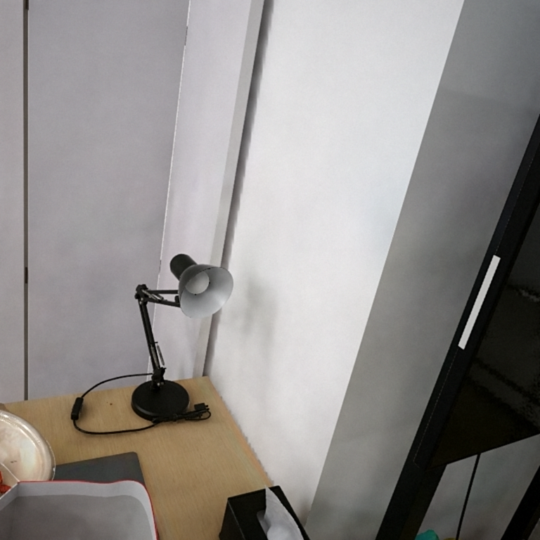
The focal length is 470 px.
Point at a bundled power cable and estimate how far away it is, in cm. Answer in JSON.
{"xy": [198, 408], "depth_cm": 117.6}
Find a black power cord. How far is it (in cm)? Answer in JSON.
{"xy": [78, 401], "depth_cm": 110.8}
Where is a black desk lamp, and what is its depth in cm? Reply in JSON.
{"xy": [198, 299], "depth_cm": 98.9}
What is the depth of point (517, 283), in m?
0.486
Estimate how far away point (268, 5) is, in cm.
101.8
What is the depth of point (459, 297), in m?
0.840
